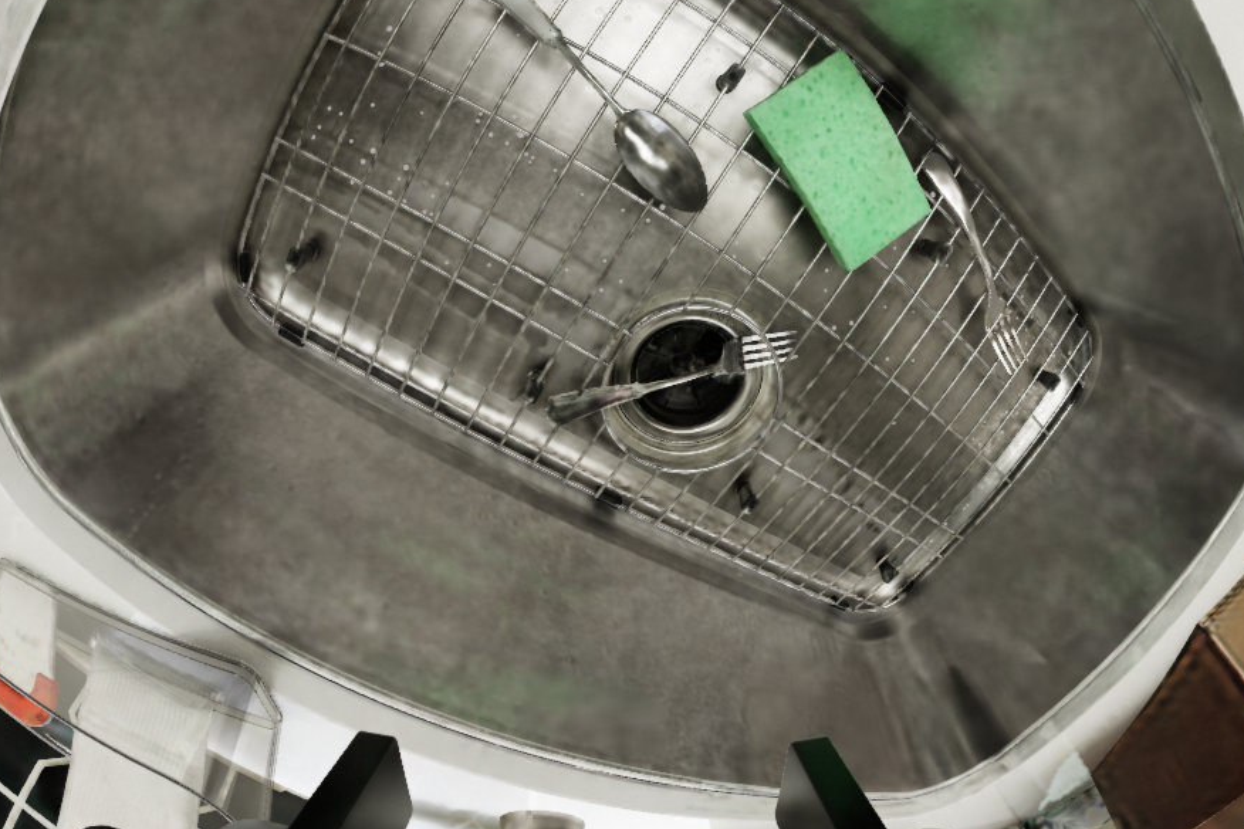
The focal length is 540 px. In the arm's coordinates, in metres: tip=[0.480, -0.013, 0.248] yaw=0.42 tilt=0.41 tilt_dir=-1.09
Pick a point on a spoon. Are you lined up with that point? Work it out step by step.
Spoon: at (662, 172)
Spot straight below the gripper: (589, 304)
Error right in the image ≈ 0.043 m
Error up in the image ≈ 0.091 m
Image right, in the arm's axes = (cos(yaw), sin(yaw)) = (cos(0.42), sin(0.42)) = (0.913, 0.408)
Image up, in the arm's axes = (-sin(yaw), cos(yaw)) = (-0.408, 0.913)
Move = error right × image right + error up × image up = 0.043 × (0.913, 0.408) + 0.091 × (-0.408, 0.913) = (0.002, 0.101) m
Goal = tip + move = (0.480, -0.013) + (0.002, 0.101) = (0.482, 0.088) m
Distance to move = √(0.002² + 0.101²) = 0.101 m
Lined up (within 0.02 m)? 0.101 ≥ 0.02, so no
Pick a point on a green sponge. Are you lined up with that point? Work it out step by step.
Green sponge: at (849, 185)
Spot straight below the gripper: (589, 304)
Error right in the image ≈ 0.158 m
Error up in the image ≈ 0.093 m
Image right, in the arm's axes = (cos(yaw), sin(yaw)) = (cos(0.42), sin(0.42)) = (0.913, 0.408)
Image up, in the arm's axes = (-sin(yaw), cos(yaw)) = (-0.408, 0.913)
Move = error right × image right + error up × image up = 0.158 × (0.913, 0.408) + 0.093 × (-0.408, 0.913) = (0.106, 0.149) m
Goal = tip + move = (0.480, -0.013) + (0.106, 0.149) = (0.586, 0.136) m
Distance to move = √(0.106² + 0.149²) = 0.183 m
Lined up (within 0.02 m)? 0.183 ≥ 0.02, so no
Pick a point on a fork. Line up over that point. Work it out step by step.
Fork: at (558, 416)
Spot straight below the gripper: (589, 304)
Error right in the image ≈ -0.021 m
Error up in the image ≈ -0.064 m
Image right, in the arm's axes = (cos(yaw), sin(yaw)) = (cos(0.42), sin(0.42)) = (0.913, 0.408)
Image up, in the arm's axes = (-sin(yaw), cos(yaw)) = (-0.408, 0.913)
Move = error right × image right + error up × image up = -0.021 × (0.913, 0.408) + (-0.064) × (-0.408, 0.913) = (0.007, -0.067) m
Goal = tip + move = (0.480, -0.013) + (0.007, -0.067) = (0.487, -0.080) m
Distance to move = √(0.007² + (-0.067)²) = 0.067 m
Lined up already (within 0.02 m)? 0.067 ≥ 0.02, so no
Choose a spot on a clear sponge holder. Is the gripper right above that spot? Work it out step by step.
Clear sponge holder: at (172, 730)
Spot straight below the gripper: (589, 304)
Error right in the image ≈ -0.147 m
Error up in the image ≈ -0.054 m
Image right, in the arm's axes = (cos(yaw), sin(yaw)) = (cos(0.42), sin(0.42)) = (0.913, 0.408)
Image up, in the arm's axes = (-sin(yaw), cos(yaw)) = (-0.408, 0.913)
Move = error right × image right + error up × image up = -0.147 × (0.913, 0.408) + (-0.054) × (-0.408, 0.913) = (-0.112, -0.109) m
Goal = tip + move = (0.480, -0.013) + (-0.112, -0.109) = (0.368, -0.122) m
Distance to move = √((-0.112)² + (-0.109)²) = 0.156 m
Lined up (within 0.02 m)? 0.156 ≥ 0.02, so no
